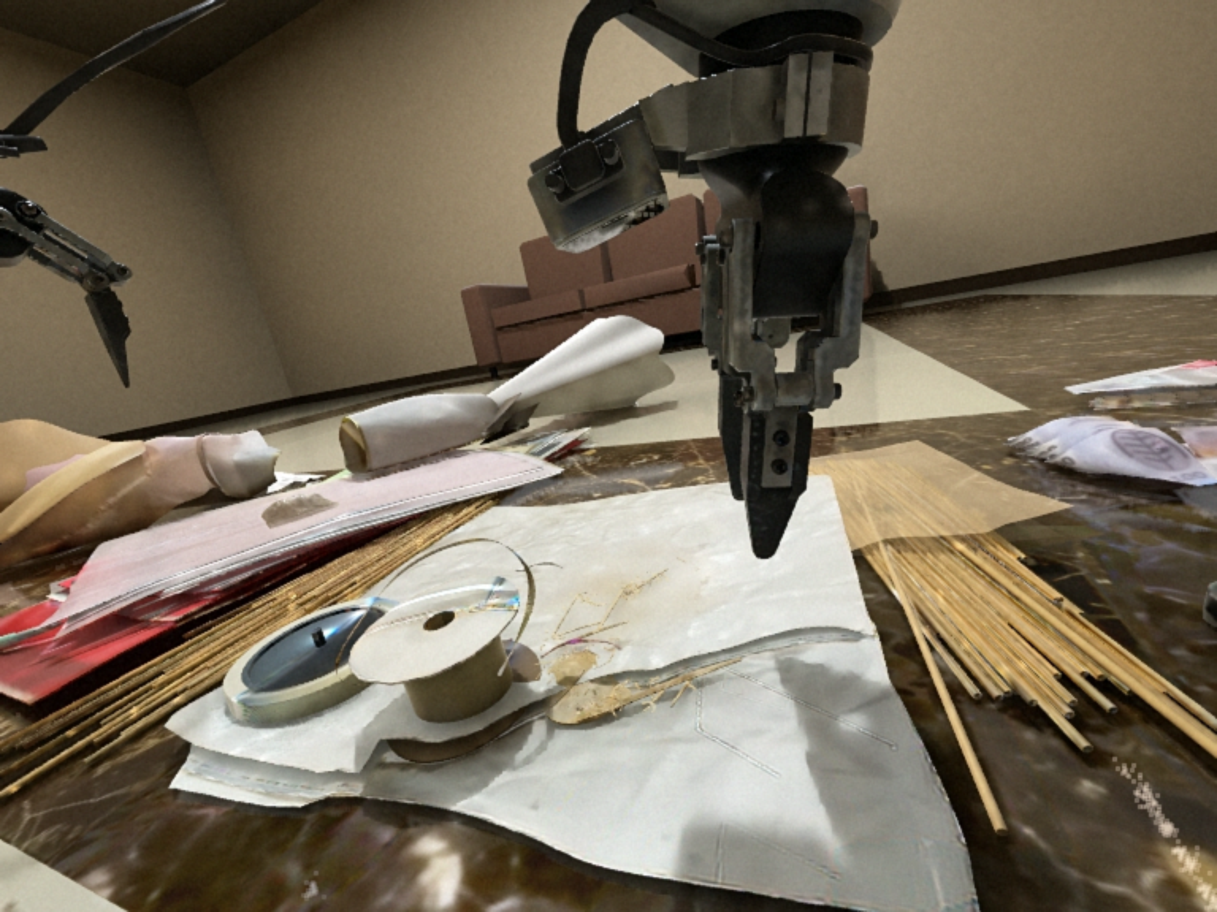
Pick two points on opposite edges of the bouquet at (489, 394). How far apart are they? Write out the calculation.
True size ≈ 56.5 cm
Edges: (339, 434), (660, 350)
Apparent size = √((660 − 339)² + (434 − 350)²) = 332 px
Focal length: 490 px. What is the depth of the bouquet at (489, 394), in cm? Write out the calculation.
Depth = focal length × true size / apparent size = 490 × 56.5 / 332 = 83.4 cm
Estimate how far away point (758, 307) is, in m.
0.153
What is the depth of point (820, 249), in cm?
13.4
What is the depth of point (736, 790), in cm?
16.8
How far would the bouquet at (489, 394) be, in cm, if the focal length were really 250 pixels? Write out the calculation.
Depth = focal length × true size / apparent size = 250 × 56.5 / 332 = 42.5 cm
